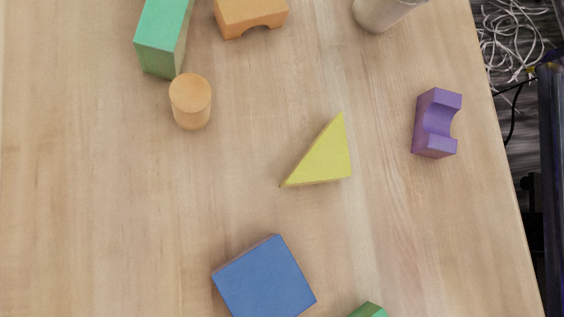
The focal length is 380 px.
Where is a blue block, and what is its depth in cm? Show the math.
Pixel: (271, 285)
Edges: (229, 309), (299, 267)
Apparent size = √((299 − 229)² + (309 − 267)²) = 82 px
Real size ≈ 7.5 cm
Depth = focal length × real size ÷ apparent size = 380 × 7.5 ÷ 82 = 34.8 cm
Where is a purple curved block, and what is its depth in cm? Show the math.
Pixel: (436, 111)
Edges: (432, 158), (441, 88)
Apparent size = √((441 − 432)² + (158 − 88)²) = 71 px
Real size ≈ 8.5 cm
Depth = focal length × real size ÷ apparent size = 380 × 8.5 ÷ 71 = 45.5 cm
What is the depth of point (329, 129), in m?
0.412
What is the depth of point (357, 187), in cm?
44.5
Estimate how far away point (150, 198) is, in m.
0.391
